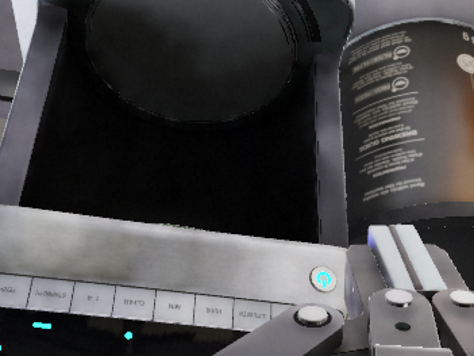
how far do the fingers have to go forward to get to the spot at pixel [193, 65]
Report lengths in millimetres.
About 295 mm
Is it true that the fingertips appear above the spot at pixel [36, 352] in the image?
Yes
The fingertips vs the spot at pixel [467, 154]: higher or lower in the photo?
Lower
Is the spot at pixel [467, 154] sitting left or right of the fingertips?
Right
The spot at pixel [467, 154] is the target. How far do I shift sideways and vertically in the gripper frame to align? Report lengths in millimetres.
Right by 95 mm, down by 40 mm
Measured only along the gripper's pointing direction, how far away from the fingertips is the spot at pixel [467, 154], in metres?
About 0.230 m
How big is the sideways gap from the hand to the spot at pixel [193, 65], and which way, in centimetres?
Left by 8.7 cm
